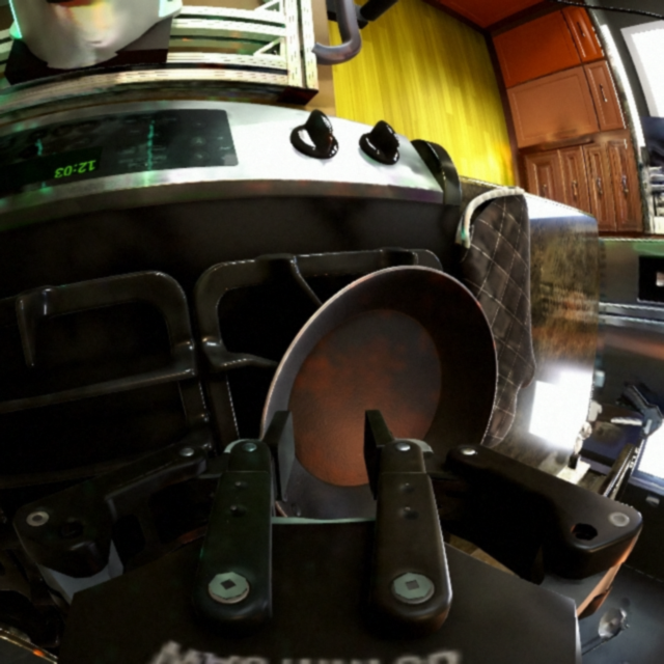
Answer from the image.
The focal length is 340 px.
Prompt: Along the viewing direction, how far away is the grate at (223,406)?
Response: Close to 22.3 centimetres.

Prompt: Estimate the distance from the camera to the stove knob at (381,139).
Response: Around 29.5 centimetres.

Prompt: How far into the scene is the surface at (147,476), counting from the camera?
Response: It's about 7.1 centimetres away.

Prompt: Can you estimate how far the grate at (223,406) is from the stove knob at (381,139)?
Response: 28.3 centimetres or so.

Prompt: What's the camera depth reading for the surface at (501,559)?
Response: The depth is 6.7 centimetres.

